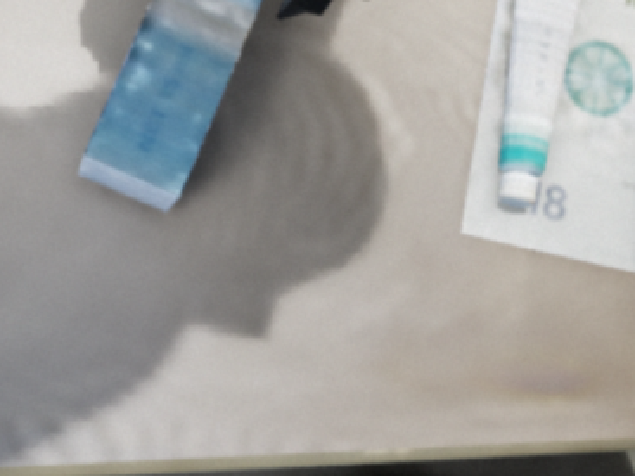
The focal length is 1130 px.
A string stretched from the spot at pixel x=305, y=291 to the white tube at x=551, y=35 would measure 16.0 centimeters.
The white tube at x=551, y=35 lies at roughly 50.7 centimeters from the camera.
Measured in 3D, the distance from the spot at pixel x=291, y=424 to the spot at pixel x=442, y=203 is 11.7 centimeters.
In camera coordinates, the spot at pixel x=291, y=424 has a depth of 46.8 centimeters.
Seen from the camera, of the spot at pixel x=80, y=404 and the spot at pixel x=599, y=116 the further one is the spot at pixel x=599, y=116.
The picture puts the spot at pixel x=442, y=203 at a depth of 49.7 centimeters.
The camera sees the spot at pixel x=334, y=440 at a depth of 47.2 centimeters.
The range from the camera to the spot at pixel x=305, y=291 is 47.6 centimeters.
